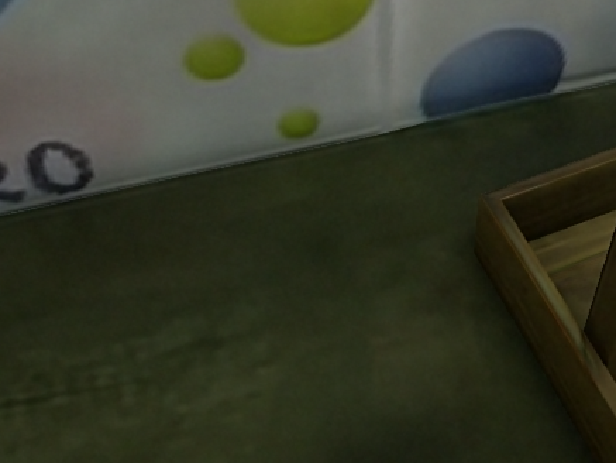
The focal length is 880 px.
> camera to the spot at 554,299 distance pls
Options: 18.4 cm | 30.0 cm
30.0 cm
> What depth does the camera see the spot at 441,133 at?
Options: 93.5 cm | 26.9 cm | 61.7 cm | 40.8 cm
40.8 cm
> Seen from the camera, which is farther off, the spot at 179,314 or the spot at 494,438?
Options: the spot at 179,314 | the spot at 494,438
the spot at 179,314
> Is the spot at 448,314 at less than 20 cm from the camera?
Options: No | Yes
No
